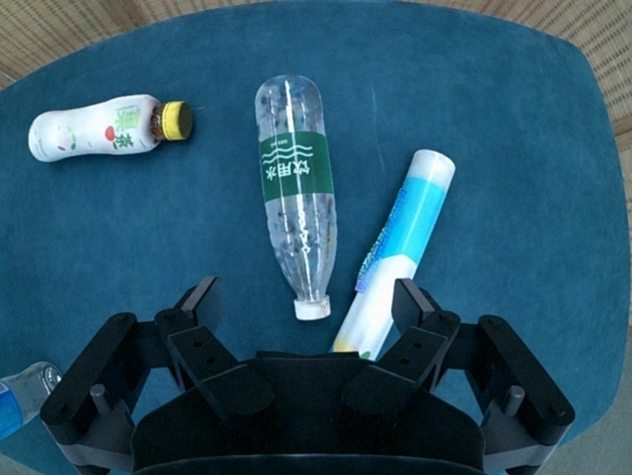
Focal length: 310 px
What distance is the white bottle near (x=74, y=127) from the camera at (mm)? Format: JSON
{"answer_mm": 252}
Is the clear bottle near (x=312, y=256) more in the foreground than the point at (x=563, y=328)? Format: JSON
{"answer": true}
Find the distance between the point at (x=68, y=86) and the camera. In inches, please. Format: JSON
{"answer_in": 12.2}
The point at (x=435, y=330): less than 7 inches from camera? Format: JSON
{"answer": true}
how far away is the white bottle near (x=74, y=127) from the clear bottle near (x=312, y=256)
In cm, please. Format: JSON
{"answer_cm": 29.4}
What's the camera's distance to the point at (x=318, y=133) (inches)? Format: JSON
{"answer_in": 10.4}
